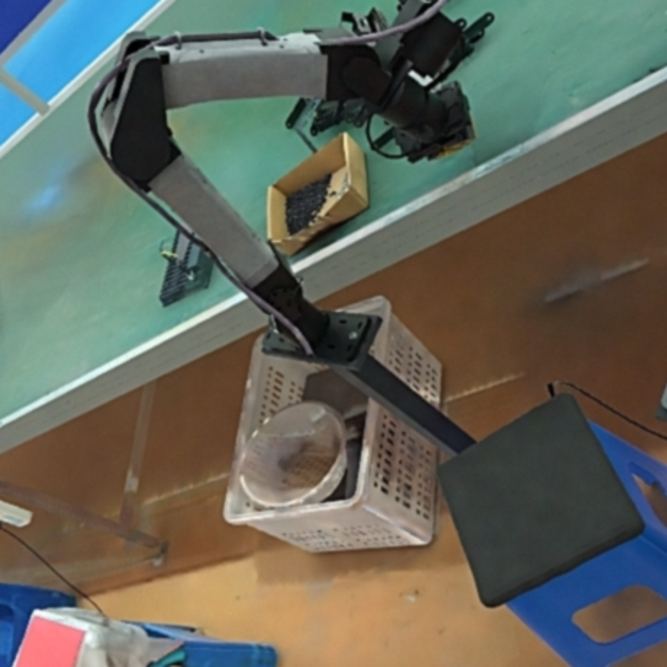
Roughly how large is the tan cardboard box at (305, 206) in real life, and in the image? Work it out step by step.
True size ~ 19.2 cm
Endpoints: (268, 234), (366, 162)
Size in the image = sqrt((366 - 268)**2 + (234 - 162)**2) = 122 px
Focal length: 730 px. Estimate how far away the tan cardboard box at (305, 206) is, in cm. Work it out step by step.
Distance = focal length * true size / size in the image = 730 * 19.2 / 122 = 114.9 cm
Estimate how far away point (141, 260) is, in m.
1.562
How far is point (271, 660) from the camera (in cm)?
184.9
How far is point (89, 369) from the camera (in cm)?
151.0
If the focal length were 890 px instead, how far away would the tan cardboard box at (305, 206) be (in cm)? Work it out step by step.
Distance = focal length * true size / size in the image = 890 * 19.2 / 122 = 140.1 cm
